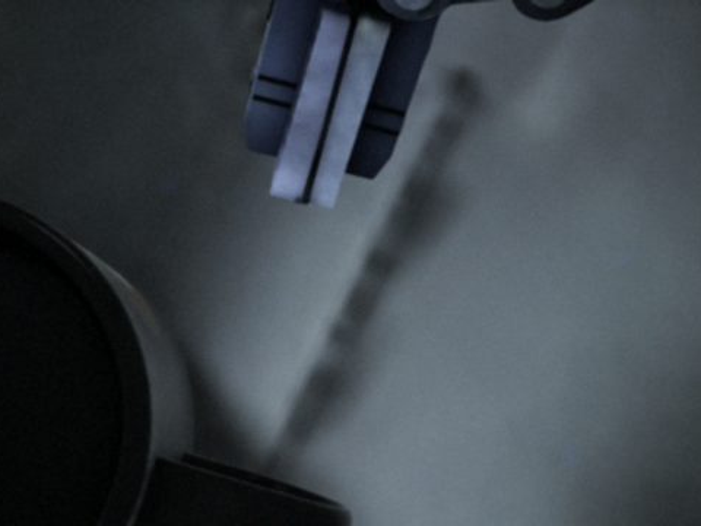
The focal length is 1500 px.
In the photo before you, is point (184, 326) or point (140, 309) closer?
point (140, 309)

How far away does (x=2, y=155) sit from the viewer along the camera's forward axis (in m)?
0.366

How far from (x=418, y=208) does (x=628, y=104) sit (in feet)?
0.193

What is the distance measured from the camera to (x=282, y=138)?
0.240 m

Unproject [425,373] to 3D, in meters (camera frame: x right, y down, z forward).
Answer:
(0.018, 0.027, 0.363)

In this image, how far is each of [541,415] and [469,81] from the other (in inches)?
3.31

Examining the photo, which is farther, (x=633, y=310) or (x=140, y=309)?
(x=633, y=310)

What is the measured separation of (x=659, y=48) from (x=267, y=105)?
16.8 centimetres

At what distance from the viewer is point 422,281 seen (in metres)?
0.366

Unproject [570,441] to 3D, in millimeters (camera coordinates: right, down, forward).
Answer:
(53, 43, 363)

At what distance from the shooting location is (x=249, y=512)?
0.291m

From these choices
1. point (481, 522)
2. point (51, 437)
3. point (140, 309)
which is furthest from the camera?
point (481, 522)

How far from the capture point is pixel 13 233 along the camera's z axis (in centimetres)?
27.4

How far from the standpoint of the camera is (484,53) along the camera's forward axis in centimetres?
37.3

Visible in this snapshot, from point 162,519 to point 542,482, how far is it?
0.113m

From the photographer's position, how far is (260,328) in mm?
363

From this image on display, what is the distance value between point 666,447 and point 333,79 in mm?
173

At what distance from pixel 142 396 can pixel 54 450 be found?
0.021 metres

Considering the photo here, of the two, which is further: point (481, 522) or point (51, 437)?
point (481, 522)

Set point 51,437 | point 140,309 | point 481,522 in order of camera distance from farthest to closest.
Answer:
point 481,522 > point 140,309 > point 51,437

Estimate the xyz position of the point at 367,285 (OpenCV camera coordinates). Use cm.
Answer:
(0.4, 0.5, 36.5)

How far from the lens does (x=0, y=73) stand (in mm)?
368

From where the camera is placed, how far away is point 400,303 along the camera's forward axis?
365mm
